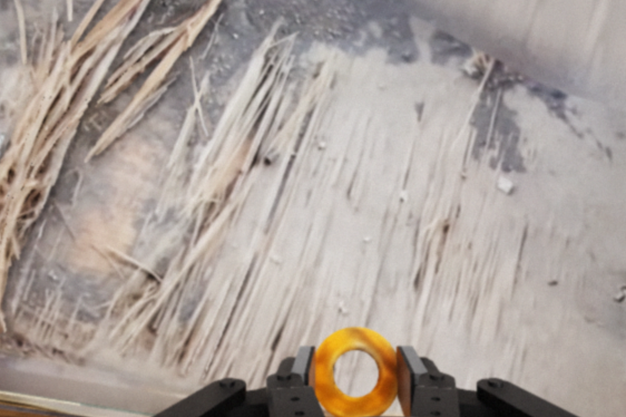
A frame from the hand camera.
TCP correction for the dry strand @ x=25, y=60	Left 12 inches, then up 8 inches
end effector to the dry strand @ x=25, y=60 axial	8 inches
